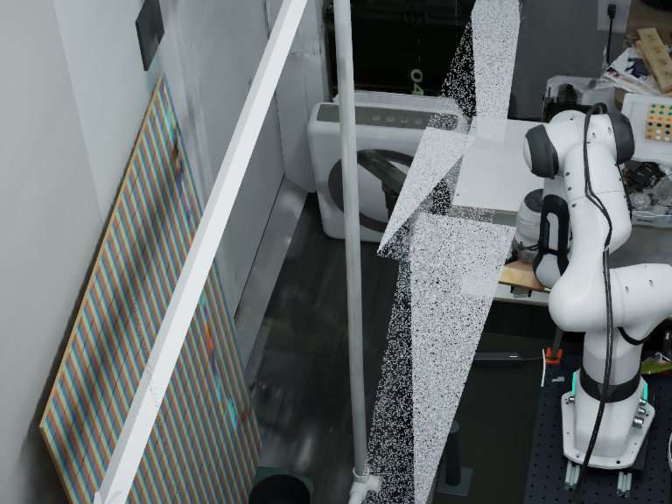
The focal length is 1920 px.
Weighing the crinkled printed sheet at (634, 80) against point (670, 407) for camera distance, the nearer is point (670, 407).
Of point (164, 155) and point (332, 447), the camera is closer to point (164, 155).
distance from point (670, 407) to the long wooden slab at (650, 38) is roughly 1.2 meters
